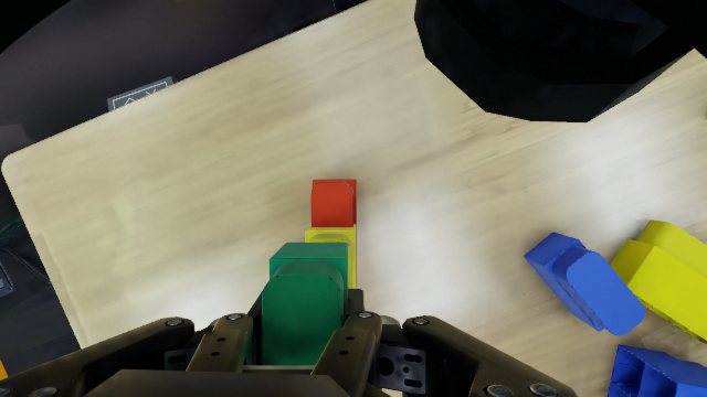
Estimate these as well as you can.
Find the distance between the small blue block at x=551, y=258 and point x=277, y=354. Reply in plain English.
Roughly 8.8 inches in a straight line.
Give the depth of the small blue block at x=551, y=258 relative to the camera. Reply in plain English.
11.4 inches or so.
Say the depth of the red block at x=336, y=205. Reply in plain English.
The red block at x=336, y=205 sits about 10.6 inches away.
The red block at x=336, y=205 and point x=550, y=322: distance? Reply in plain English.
They're about 8.1 inches apart.
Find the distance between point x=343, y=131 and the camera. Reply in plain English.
About 12.8 inches from the camera.
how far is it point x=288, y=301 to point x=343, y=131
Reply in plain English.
Around 8.0 inches, point to point.
